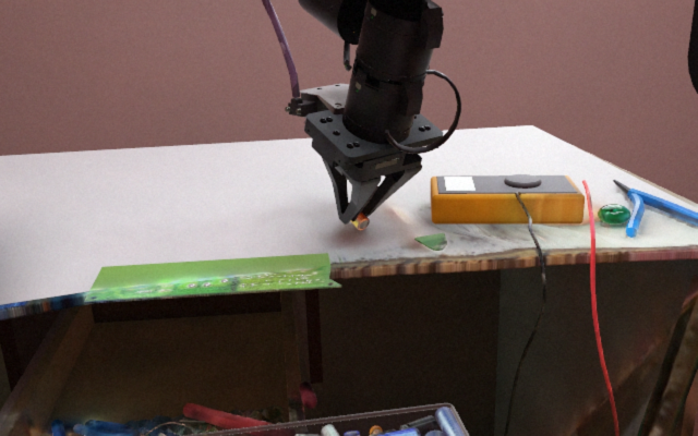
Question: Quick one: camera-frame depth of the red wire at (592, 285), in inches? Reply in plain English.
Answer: Maybe 22 in.

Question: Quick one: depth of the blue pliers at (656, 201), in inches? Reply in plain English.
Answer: Maybe 25 in.

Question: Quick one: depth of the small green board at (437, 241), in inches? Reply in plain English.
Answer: Maybe 23 in.

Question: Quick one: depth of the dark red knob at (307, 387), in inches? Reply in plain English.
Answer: Maybe 25 in.

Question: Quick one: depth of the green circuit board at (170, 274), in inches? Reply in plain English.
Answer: Maybe 21 in.

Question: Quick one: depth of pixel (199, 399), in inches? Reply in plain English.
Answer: Maybe 28 in.

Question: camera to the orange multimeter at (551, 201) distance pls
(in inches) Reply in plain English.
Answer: Roughly 24 in.

